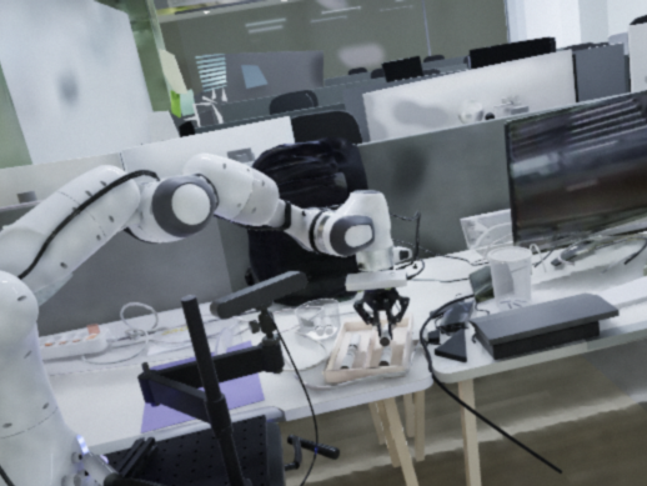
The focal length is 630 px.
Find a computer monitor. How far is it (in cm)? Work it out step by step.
Pixel: (642, 154)
Opposite edges: (592, 101), (620, 224)
Apparent size = √((620 - 592)² + (224 - 101)²) = 126 px
Physical size ≈ 36.3 cm
Depth = focal length × physical size / apparent size = 630 × 36.3 / 126 = 181.5 cm
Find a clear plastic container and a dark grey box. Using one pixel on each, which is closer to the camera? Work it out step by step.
Clear plastic container: pixel (506, 285), depth ≈ 155.8 cm
Dark grey box: pixel (566, 315), depth ≈ 139.7 cm
Compare the depths: 139.7 < 155.8
Closer: dark grey box
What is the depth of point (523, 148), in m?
1.614
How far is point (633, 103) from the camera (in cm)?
168.5
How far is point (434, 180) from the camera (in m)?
2.052
